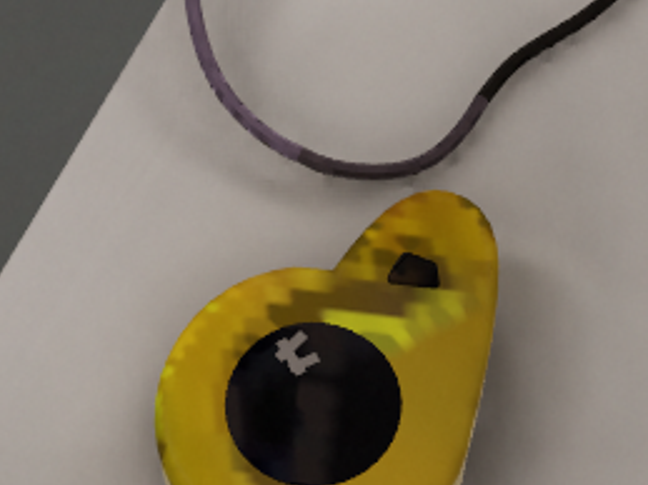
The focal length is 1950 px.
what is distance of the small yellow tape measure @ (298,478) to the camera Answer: 10.9 inches
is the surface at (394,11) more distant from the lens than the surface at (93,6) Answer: nope
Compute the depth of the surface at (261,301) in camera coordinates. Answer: 11.4 inches
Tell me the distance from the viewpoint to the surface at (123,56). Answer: 49.1 inches
